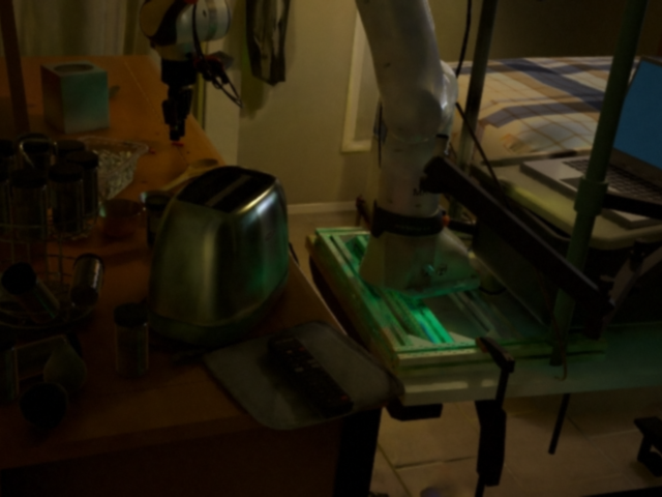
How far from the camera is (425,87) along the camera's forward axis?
1364 mm

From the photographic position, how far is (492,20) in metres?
1.71

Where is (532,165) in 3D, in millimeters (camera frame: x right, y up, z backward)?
(401, 166, -1751)

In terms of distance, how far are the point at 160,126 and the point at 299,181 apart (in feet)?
5.79

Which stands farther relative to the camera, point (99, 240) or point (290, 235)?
point (290, 235)

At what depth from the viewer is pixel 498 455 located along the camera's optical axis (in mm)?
1415

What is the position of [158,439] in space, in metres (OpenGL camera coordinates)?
(-0.206, -0.229, -1.042)

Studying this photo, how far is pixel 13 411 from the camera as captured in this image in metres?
1.04

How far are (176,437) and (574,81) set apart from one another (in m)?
2.73

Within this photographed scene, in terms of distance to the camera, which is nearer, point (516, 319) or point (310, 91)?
point (516, 319)

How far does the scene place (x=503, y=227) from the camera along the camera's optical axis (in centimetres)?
95.5

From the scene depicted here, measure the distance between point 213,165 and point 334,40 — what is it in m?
1.91

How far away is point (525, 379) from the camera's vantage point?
1.44 m

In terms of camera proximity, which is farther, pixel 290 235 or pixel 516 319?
pixel 290 235

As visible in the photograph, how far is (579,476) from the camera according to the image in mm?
2408

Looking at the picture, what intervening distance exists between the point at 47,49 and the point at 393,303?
2.03 meters

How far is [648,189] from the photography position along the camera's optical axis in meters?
1.68
